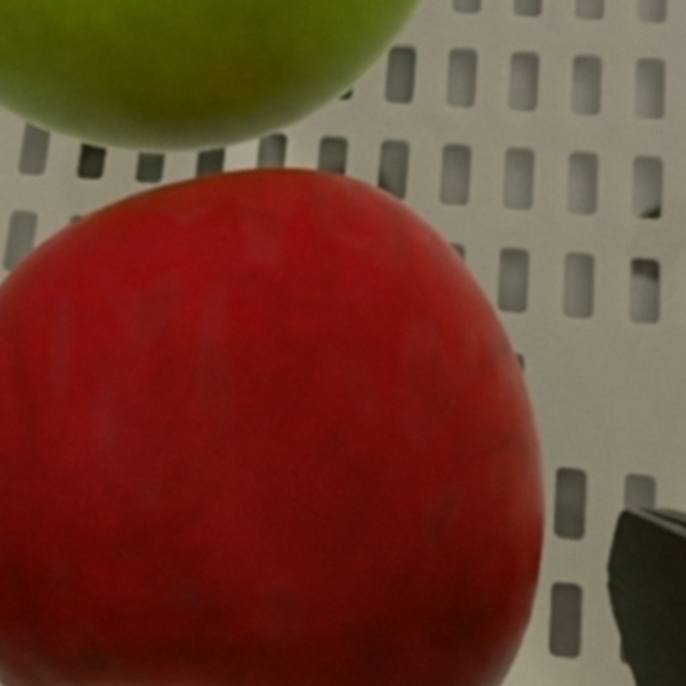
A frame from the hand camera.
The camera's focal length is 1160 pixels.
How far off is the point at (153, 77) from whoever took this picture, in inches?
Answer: Approx. 5.1 in
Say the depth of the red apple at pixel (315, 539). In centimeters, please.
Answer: Approx. 10.4 cm
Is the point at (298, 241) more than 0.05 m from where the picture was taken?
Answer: Yes
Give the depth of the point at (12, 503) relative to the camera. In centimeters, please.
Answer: Approx. 10.7 cm
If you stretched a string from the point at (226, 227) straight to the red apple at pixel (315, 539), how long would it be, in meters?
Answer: Approx. 0.031 m
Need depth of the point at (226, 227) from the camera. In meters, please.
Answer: Approx. 0.113 m
